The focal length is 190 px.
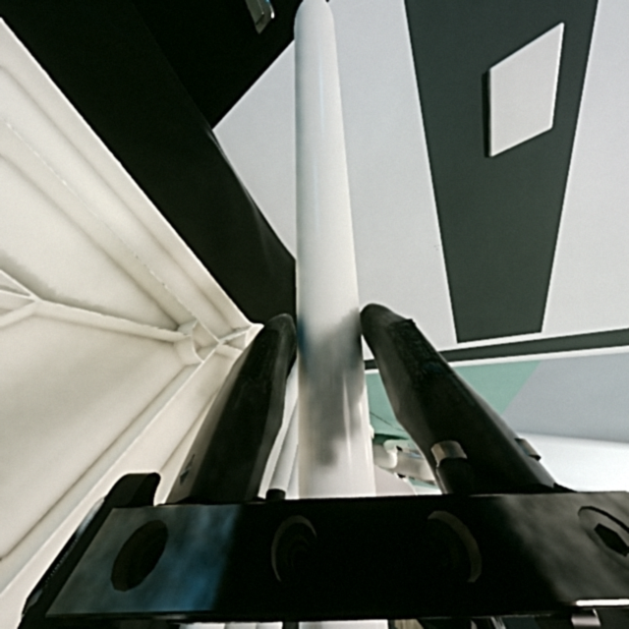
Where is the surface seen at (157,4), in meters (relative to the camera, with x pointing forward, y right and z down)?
(0.433, -0.349, -0.690)

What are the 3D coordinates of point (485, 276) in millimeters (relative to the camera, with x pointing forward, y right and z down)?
(509, 446, -99)

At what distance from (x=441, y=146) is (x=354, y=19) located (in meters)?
0.24

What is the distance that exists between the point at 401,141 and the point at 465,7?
0.15 meters

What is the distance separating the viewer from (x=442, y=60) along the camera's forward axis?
12.28 inches

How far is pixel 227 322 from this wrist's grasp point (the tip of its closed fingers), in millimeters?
245

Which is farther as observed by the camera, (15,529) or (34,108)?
(34,108)

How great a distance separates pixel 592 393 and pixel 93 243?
4.343 ft

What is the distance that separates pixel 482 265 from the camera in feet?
1.62

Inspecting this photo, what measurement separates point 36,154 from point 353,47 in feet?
1.51

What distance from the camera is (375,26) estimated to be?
306mm

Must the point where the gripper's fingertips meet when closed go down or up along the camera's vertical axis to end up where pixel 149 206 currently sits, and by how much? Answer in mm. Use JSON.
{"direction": "up", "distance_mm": 122}

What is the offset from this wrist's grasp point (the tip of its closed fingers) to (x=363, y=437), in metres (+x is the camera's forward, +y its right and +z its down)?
(-0.022, 0.014, 0.052)

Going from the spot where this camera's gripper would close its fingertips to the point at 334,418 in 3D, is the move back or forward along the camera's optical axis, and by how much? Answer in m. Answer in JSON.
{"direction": "back", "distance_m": 0.025}

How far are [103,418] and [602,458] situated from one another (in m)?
1.79

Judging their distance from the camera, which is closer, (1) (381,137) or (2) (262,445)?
(2) (262,445)

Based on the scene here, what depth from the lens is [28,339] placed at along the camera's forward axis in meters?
0.15

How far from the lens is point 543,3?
0.867 feet

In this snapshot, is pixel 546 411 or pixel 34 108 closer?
pixel 34 108

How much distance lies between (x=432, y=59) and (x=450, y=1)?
51 millimetres

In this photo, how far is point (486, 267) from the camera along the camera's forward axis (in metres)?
0.49

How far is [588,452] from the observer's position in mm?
903

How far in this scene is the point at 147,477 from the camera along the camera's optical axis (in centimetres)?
3.3

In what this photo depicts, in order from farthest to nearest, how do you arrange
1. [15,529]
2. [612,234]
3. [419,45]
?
1. [612,234]
2. [419,45]
3. [15,529]

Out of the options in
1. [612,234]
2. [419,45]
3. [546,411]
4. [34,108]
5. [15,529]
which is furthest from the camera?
[546,411]

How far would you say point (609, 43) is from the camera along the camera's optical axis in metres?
0.27

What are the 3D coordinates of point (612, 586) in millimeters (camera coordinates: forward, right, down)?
(21, 33, 30)
